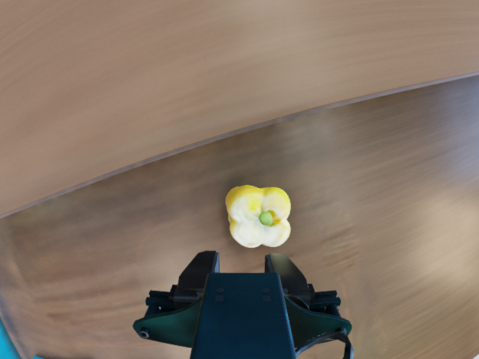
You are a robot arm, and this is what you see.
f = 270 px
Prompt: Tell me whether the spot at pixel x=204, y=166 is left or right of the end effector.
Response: left

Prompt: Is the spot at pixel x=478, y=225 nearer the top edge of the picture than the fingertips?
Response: yes

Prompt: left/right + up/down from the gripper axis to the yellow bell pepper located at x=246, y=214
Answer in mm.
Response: 3 mm right and 22 mm up

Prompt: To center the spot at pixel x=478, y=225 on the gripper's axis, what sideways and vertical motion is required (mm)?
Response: 293 mm right and 24 mm down

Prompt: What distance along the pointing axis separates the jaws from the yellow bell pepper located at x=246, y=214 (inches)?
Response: 1.4 in

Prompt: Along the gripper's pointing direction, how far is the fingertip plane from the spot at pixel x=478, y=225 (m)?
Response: 0.073 m

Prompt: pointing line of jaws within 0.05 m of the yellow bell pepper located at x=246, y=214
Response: yes

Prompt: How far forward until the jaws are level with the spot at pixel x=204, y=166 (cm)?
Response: 8.8 cm

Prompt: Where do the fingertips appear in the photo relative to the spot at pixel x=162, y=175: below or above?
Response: below

